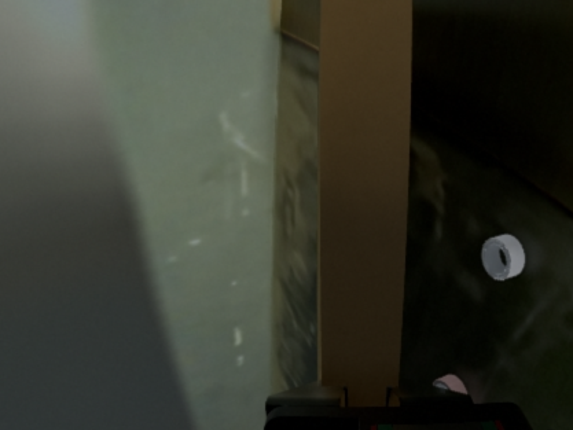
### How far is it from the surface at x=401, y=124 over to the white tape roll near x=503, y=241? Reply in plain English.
Straight-line distance, the surface at x=401, y=124 to the white tape roll near x=503, y=241: 30.5 cm.

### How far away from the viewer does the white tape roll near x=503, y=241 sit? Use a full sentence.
The photo places the white tape roll near x=503, y=241 at a depth of 38.2 cm.

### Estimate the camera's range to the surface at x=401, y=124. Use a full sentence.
The camera's distance to the surface at x=401, y=124 comes out to 12.1 cm.

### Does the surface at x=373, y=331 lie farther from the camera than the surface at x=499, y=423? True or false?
True.

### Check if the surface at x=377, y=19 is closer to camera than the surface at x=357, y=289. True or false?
True.

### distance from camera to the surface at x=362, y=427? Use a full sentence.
From the viewpoint of this photo, the surface at x=362, y=427 is 11.2 cm away.

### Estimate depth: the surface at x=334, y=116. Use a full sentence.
The surface at x=334, y=116 lies at roughly 12.2 cm from the camera.

